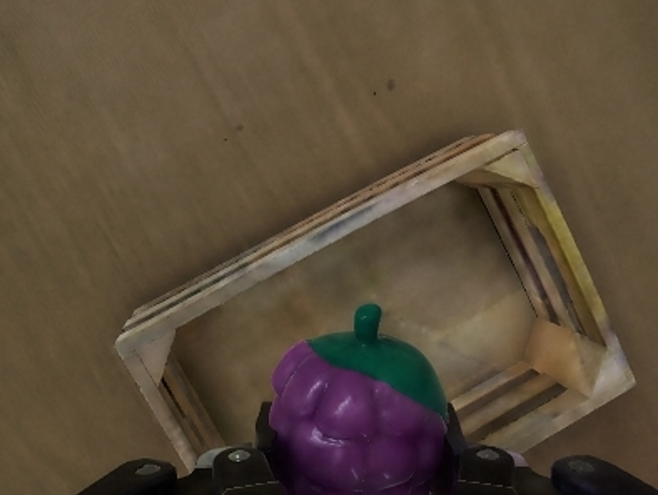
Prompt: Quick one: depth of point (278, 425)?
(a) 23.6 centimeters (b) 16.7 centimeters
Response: b

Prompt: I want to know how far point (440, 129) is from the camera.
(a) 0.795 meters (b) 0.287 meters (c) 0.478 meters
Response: b

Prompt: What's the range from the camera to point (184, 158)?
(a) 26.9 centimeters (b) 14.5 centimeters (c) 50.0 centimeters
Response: a

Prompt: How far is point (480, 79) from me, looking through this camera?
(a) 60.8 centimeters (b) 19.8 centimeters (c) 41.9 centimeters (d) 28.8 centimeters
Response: d

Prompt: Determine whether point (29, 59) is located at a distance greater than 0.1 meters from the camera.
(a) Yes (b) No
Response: a

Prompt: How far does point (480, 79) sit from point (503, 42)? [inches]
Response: 0.8 inches

